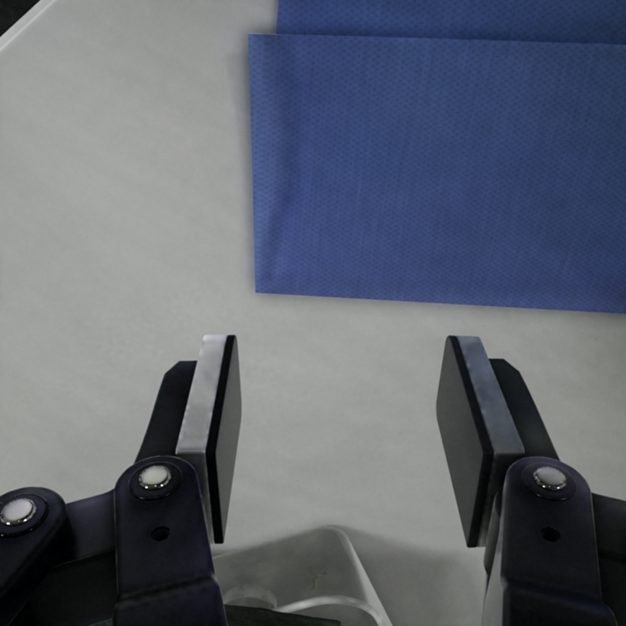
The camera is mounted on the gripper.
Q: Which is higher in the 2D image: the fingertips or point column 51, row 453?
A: The fingertips.
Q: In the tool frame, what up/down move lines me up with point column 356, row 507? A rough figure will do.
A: 7 in down.
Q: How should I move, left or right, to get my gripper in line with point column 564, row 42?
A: Right.
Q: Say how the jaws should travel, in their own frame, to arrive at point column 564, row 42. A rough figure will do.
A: 3 in right; 2 in up; 5 in forward.
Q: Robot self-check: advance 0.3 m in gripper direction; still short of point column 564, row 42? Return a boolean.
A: False
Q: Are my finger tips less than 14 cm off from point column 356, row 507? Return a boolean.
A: False
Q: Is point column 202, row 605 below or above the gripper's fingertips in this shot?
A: Below.
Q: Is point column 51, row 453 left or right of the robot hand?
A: Left.
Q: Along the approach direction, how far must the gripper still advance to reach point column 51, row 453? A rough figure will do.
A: 5 in.
